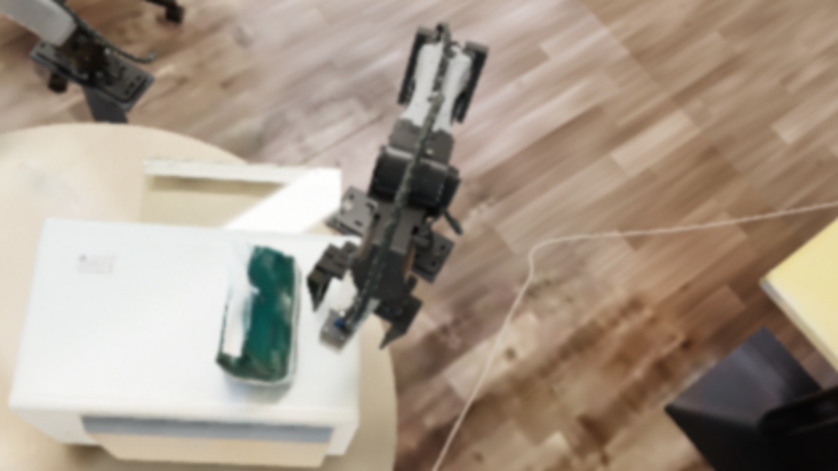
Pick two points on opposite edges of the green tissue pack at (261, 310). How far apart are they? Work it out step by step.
Actual size ~ 16.9 cm
Edges: (255, 382), (267, 245)
Size in the image = sqrt((267 - 255)**2 + (382 - 245)**2) = 138 px
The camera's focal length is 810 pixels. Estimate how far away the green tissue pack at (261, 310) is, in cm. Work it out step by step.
Distance from the camera = focal length * actual size / size in the image = 810 * 16.9 / 138 = 99.2 cm
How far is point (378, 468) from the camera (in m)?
1.257
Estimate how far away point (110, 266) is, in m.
1.041
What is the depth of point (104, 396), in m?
0.982
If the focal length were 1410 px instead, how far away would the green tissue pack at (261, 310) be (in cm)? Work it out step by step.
Distance from the camera = focal length * actual size / size in the image = 1410 * 16.9 / 138 = 172.7 cm
